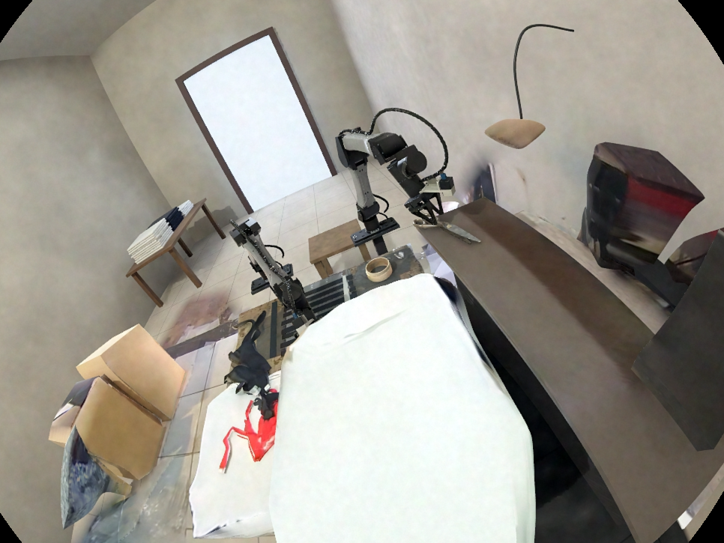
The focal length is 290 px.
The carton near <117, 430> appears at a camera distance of 934 mm.
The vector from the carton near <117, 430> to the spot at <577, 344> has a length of 1792 mm.
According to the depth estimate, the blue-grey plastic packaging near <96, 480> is 705 mm from the camera.
